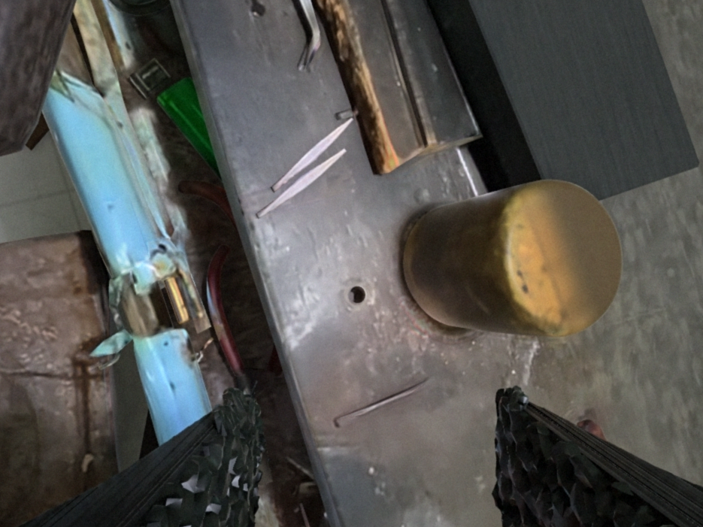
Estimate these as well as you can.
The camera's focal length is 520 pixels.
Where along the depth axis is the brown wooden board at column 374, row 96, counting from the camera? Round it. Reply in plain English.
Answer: Around 9 inches.
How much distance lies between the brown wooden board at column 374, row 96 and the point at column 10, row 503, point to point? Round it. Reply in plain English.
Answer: About 9 inches apart.
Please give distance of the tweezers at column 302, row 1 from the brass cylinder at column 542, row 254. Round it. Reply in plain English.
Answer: The distance is about 6 inches.
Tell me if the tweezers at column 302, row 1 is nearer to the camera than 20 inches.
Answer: yes
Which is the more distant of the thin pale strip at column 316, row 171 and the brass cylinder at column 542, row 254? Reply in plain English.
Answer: The more distant is the thin pale strip.
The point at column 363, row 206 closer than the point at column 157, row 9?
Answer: yes
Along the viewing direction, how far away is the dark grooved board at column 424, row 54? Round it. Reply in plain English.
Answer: It's about 9 inches away.
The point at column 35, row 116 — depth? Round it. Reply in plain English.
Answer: It's roughly 5 inches from the lens.
